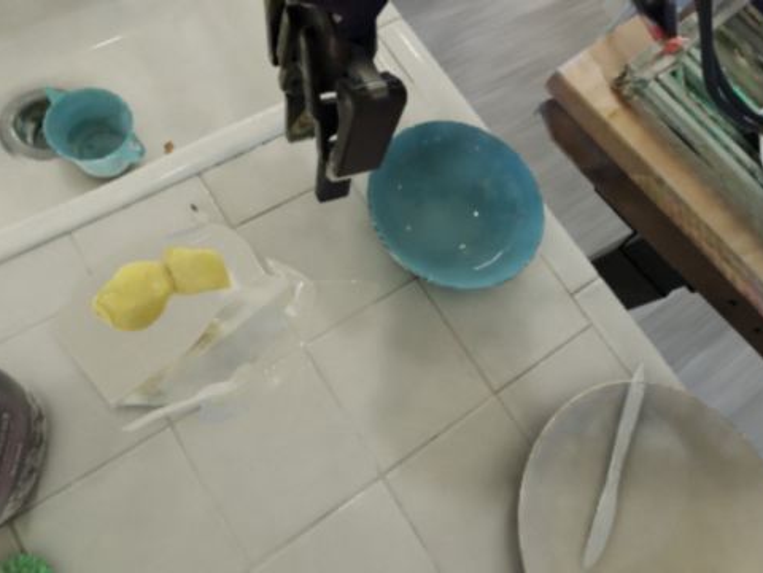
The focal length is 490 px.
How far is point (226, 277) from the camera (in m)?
0.37
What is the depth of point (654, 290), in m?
0.79
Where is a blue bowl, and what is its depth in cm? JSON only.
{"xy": [437, 206], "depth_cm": 42.8}
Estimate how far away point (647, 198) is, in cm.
67.4
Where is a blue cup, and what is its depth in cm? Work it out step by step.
Position in the image: (81, 121)
Endpoints: (94, 87), (94, 176)
Size in pixels = 176 − 87 = 89 px
True size ≈ 10.1 cm
Depth = focal length × true size ÷ size in pixels = 490 × 10.1 ÷ 89 = 55.6 cm
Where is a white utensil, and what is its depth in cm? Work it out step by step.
Position in the image: (635, 393)
Endpoints: (590, 566), (645, 366)
Size in pixels = √((645 − 590)² + (566 − 366)²) = 207 px
True size ≈ 15.2 cm
Depth = focal length × true size ÷ size in pixels = 490 × 15.2 ÷ 207 = 36.0 cm
